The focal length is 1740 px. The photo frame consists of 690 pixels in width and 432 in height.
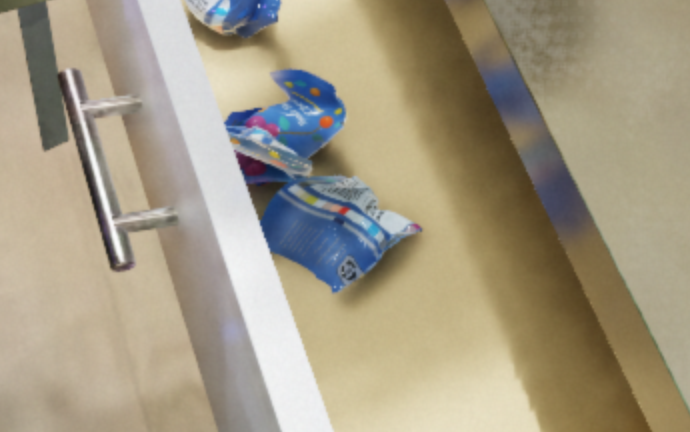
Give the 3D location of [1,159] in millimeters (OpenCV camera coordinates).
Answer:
(-374, -62, 1929)

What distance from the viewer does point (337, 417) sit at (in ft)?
2.671

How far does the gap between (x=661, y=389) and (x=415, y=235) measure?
262 mm

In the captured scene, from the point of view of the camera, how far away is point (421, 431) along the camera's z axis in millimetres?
811

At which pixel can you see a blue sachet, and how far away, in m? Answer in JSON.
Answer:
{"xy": [345, 249], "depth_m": 0.866}

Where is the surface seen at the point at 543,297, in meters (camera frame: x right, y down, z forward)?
(0.099, 0.040, 0.864)

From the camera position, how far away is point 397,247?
2.892 feet

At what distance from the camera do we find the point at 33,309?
180.0cm

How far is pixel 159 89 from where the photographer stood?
31.58 inches

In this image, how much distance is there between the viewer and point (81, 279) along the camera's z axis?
1827 millimetres

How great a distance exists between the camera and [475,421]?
2.674 ft

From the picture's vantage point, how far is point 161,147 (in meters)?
0.835
